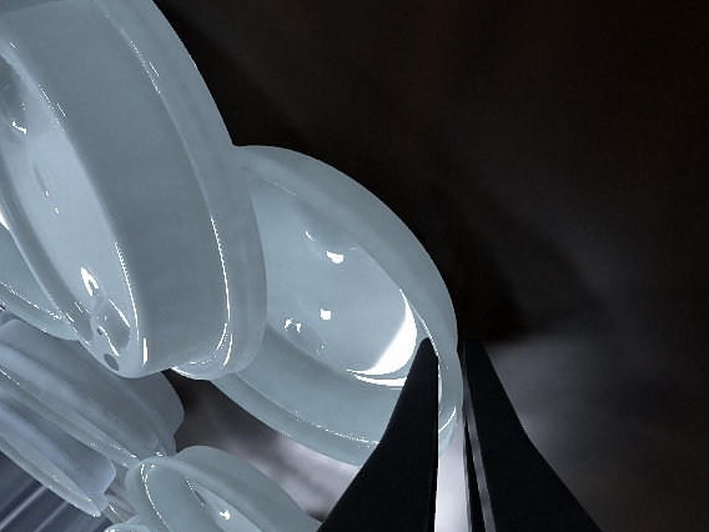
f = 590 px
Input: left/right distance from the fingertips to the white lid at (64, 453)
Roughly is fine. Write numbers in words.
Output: left: seventeen centimetres
